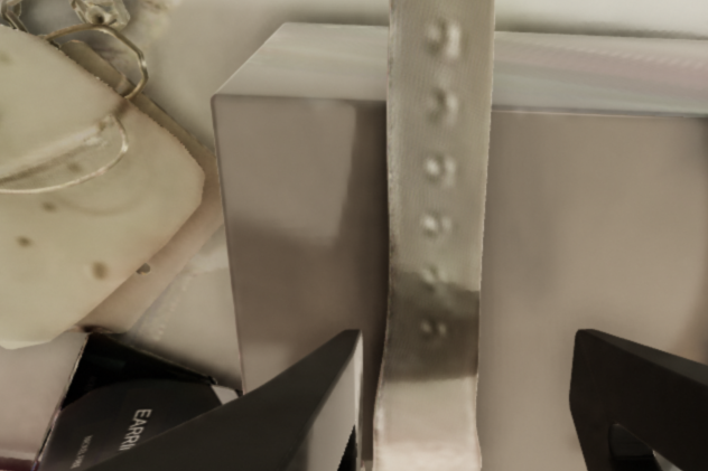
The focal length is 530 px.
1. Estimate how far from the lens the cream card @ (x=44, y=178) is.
From the lens, the cream card @ (x=44, y=178) is about 12.9 centimeters away.
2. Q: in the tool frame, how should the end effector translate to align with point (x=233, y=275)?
To point right at point (x=233, y=275), I need to shift 3.9 centimeters left and 1.2 centimeters up.
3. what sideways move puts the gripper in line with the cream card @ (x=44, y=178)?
In the left-right direction, the cream card @ (x=44, y=178) is displaced from the claw by 9.7 centimeters left.
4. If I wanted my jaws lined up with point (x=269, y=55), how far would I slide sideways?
The sideways correction needed to align the end effector with point (x=269, y=55) is 3.4 centimeters left.
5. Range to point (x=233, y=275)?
Along the camera's viewing axis, point (x=233, y=275) is 8.8 centimeters out.
